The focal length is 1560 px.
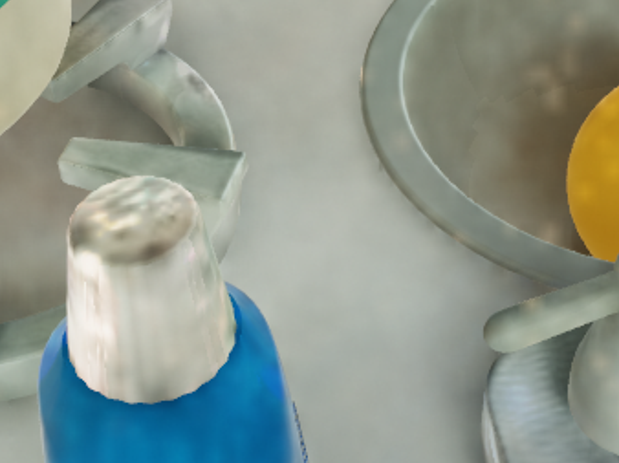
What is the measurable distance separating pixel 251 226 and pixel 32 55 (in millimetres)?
70

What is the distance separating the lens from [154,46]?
42.7cm

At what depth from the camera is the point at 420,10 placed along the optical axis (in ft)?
1.477

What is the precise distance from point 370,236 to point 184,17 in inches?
4.23

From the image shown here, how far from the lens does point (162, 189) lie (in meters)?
0.222

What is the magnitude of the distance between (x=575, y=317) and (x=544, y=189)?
0.633ft

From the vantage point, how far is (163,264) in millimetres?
213

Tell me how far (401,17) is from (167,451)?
0.805 feet

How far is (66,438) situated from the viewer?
230mm

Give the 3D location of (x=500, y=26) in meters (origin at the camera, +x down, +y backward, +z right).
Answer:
(-0.063, -0.480, 0.058)

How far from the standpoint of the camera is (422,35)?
17.73 inches

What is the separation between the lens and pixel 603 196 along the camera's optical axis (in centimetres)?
42.0

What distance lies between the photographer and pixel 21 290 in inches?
15.18

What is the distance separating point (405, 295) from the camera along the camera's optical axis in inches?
14.84

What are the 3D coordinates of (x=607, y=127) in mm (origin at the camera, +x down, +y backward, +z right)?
(-28, -423, 79)

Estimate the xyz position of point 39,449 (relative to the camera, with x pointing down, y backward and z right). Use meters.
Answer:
(0.049, -0.351, -0.061)
